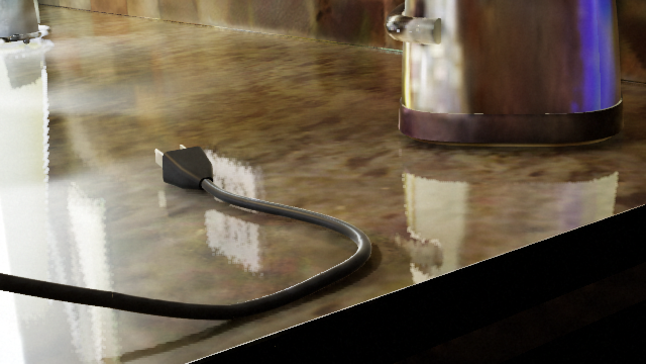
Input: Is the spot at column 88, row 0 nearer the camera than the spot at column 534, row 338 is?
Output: no
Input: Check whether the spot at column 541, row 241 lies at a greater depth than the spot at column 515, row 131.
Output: no
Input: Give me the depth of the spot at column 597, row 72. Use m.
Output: The spot at column 597, row 72 is at a depth of 0.486 m.
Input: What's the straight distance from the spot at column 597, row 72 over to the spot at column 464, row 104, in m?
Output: The 3D distance between the spot at column 597, row 72 and the spot at column 464, row 104 comes to 0.065 m.
